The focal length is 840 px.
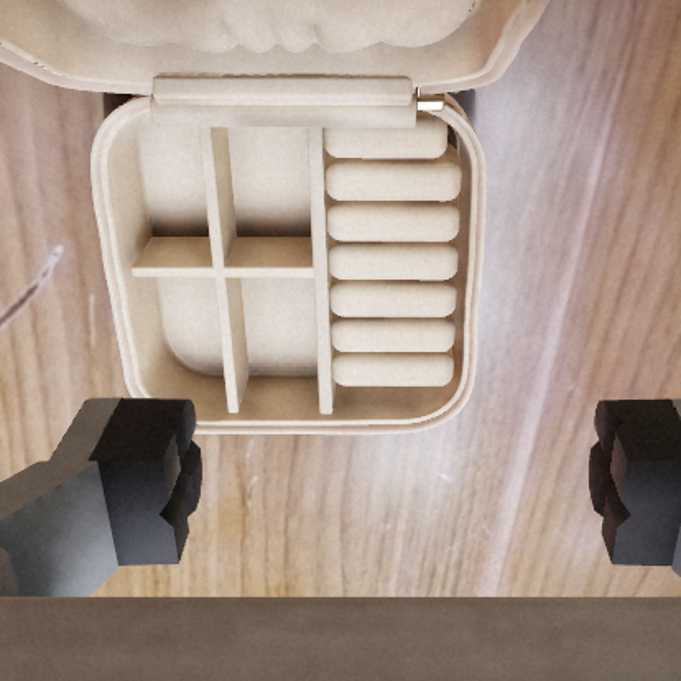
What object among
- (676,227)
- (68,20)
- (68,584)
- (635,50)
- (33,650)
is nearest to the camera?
(33,650)

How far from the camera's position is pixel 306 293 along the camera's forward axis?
0.848 ft

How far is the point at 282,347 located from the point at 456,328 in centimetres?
5.6

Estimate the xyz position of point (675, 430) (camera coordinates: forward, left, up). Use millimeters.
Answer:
(110, -45, -12)

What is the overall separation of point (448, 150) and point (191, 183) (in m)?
0.074

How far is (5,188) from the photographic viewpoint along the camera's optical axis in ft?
0.825

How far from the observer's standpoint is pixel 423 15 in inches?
6.76

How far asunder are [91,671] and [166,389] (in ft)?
0.638

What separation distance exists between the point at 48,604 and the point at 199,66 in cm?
15.4

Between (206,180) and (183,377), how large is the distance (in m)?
0.074

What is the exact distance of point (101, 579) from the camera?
115 millimetres

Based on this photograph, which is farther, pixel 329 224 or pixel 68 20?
pixel 329 224

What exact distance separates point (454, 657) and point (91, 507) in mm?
59

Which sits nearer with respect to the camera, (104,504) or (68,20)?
(104,504)

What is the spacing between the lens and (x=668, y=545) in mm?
111

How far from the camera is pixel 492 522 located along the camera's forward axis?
304 millimetres

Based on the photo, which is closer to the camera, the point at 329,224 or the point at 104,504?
the point at 104,504

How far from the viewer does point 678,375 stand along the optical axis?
0.884ft

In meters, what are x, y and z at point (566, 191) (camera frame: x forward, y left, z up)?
(0.241, -0.066, 0.043)

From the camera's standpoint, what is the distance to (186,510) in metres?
0.126

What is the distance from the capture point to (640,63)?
0.222m

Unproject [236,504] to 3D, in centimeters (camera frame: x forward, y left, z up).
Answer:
(30.6, 3.7, -5.8)

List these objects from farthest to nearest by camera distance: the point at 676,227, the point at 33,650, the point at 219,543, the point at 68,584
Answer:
the point at 219,543 > the point at 676,227 > the point at 68,584 > the point at 33,650
